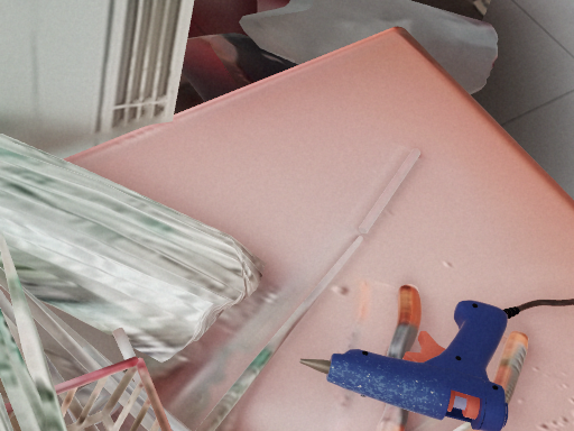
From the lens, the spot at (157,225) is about 72.8 centimeters away.
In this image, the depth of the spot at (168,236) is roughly 72.7 centimeters.
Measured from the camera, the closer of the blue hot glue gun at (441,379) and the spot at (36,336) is the spot at (36,336).
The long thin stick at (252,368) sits 71.7 centimeters from the camera.
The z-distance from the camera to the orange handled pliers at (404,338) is 74.6 centimeters.
